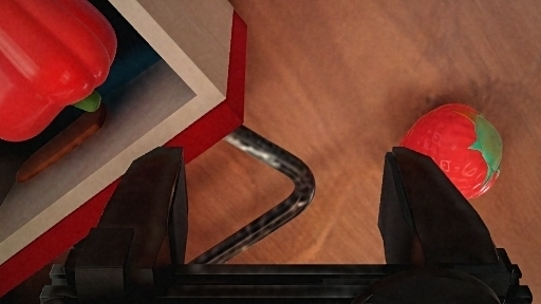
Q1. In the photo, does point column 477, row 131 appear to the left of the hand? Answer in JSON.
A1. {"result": false}

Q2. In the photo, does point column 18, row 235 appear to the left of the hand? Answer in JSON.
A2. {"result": true}

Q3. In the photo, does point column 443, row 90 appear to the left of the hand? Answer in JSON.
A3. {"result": false}

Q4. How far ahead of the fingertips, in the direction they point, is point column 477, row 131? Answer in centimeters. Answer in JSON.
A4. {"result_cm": 7.5}

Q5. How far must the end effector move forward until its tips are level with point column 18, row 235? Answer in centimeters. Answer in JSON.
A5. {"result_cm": 1.4}

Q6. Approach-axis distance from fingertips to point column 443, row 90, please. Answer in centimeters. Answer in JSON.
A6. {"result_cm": 10.4}

